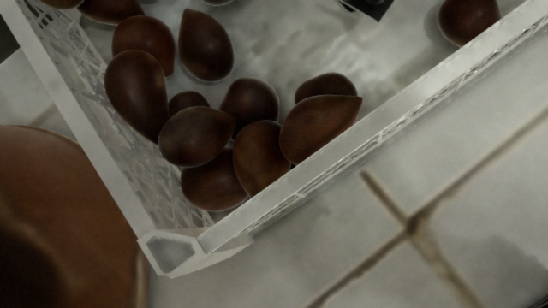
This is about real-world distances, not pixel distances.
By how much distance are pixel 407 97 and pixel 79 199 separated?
0.257 meters

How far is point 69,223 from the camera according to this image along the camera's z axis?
14.53 inches

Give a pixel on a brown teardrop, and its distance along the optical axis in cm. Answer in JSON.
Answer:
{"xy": [211, 130], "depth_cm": 38.6}

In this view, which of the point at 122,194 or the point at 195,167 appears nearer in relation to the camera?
the point at 122,194

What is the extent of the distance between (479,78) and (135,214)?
299mm

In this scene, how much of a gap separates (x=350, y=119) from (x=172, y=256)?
15.2 centimetres

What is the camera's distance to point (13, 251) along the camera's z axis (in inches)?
12.14

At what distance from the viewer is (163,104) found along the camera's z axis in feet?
1.362

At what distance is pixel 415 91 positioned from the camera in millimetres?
304

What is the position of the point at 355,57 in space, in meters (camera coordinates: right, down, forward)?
(0.072, -0.084, 0.446)

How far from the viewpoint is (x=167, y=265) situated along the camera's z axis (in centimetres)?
31.5

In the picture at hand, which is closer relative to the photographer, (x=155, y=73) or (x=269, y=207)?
(x=269, y=207)

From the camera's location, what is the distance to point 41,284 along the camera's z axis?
0.327 metres

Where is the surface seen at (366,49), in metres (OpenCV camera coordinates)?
(0.081, -0.092, 0.446)

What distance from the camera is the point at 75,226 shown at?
0.374 m

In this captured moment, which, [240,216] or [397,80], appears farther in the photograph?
[397,80]

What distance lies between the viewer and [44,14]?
414mm

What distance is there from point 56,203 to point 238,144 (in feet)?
0.450
